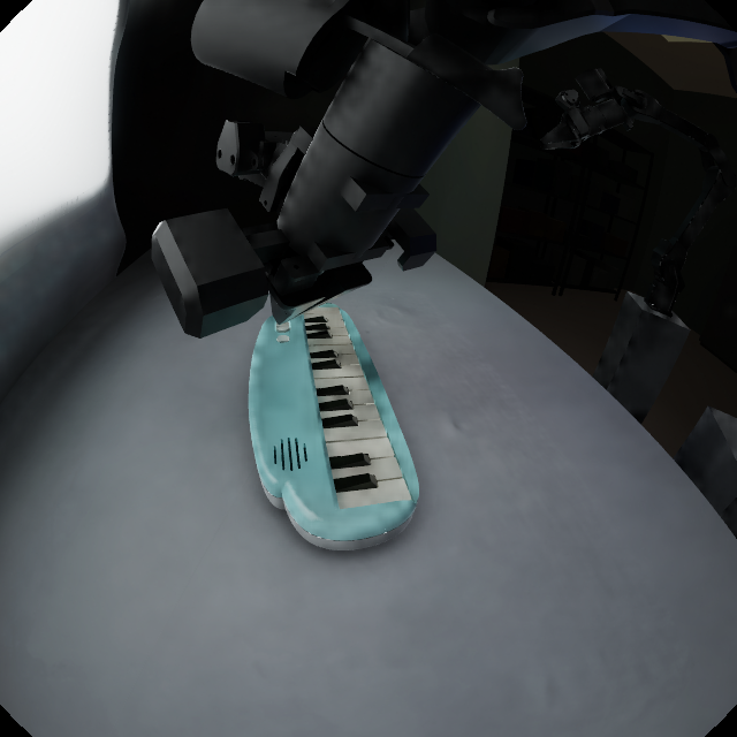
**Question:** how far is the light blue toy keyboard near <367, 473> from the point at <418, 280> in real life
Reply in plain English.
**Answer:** 0.382 m or so.

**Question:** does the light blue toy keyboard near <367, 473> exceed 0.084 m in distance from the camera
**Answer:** Yes

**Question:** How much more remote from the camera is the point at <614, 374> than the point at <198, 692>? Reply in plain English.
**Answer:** It's 0.570 m deeper.

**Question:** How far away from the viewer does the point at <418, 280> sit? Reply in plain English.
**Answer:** It's 0.491 m away.

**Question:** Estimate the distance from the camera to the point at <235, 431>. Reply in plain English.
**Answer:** 0.212 m, roughly.

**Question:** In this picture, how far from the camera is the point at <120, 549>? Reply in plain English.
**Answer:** Close to 0.128 m.

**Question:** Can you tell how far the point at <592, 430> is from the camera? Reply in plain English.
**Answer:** Somewhere near 0.237 m.

